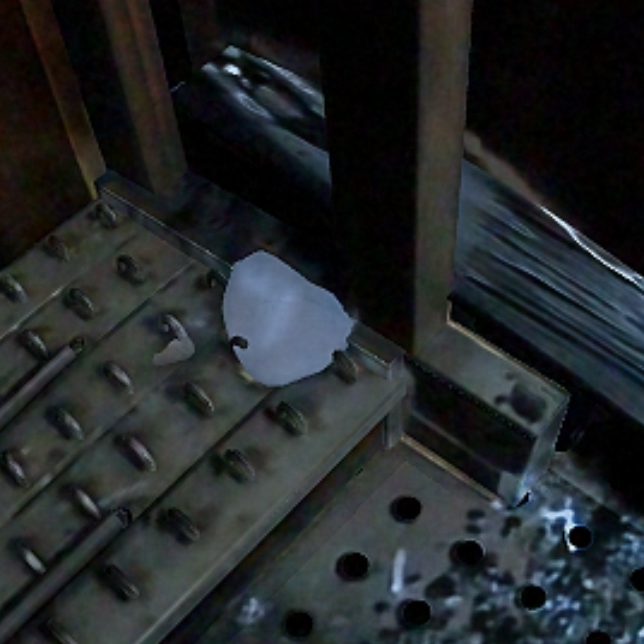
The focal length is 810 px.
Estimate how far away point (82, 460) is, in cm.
46.6
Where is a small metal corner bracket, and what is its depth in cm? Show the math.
Position in the image: (445, 400)
Edges: (403, 357), (552, 456)
Size in the image = √((552 − 403)² + (456 − 357)²) = 179 px
True size ≈ 11.2 cm
Depth = focal length × true size ÷ size in the image = 810 × 11.2 ÷ 179 = 50.7 cm
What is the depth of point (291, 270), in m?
0.510
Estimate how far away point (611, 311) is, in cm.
45.7
